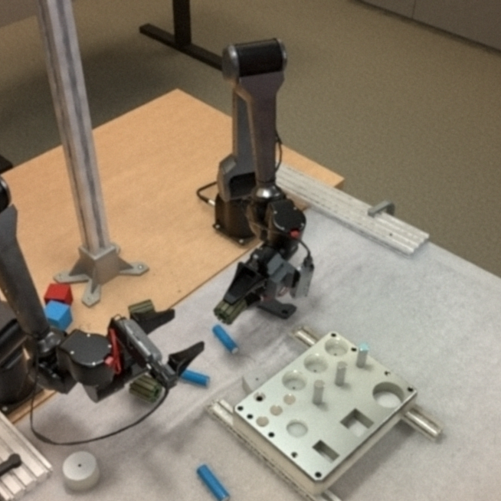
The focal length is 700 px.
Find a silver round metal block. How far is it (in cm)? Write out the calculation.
Location: (74, 473)
Endpoints: (75, 452), (87, 489)
Apparent span = sqrt((87 - 75)^2 + (489 - 452)^2) = 39 px
True span: about 5.7 cm
Depth = focal length * true span / apparent span = 700 * 5.7 / 39 = 102.3 cm
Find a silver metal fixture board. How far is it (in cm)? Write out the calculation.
Location: (355, 407)
Endpoints: (276, 472), (376, 360)
Apparent span = sqrt((376 - 276)^2 + (472 - 360)^2) = 150 px
True span: about 25.2 cm
Depth = focal length * true span / apparent span = 700 * 25.2 / 150 = 117.6 cm
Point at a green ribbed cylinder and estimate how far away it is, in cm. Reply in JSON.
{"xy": [226, 311], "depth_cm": 114.7}
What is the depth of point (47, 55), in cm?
106.3
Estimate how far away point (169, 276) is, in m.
1.396
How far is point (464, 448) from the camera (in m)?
1.115
